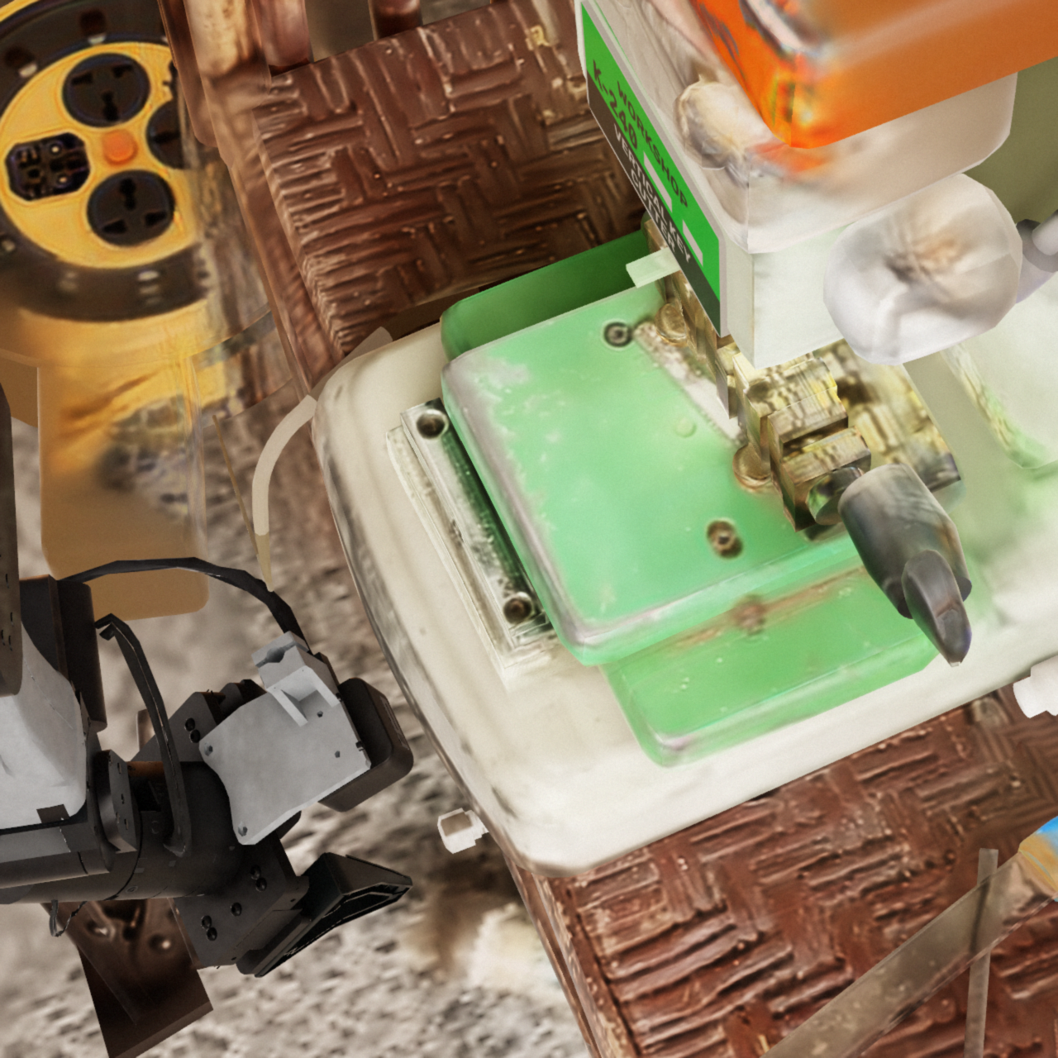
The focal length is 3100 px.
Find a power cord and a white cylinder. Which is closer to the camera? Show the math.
Power cord: pixel (283, 429), depth ≈ 113.2 cm
White cylinder: pixel (459, 828), depth ≈ 146.7 cm
Depths: 113.2 < 146.7
Answer: power cord
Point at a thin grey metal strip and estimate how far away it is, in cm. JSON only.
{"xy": [977, 1028], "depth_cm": 100.6}
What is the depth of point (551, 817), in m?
1.01
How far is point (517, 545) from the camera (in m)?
1.00
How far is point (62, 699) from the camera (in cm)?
113.8
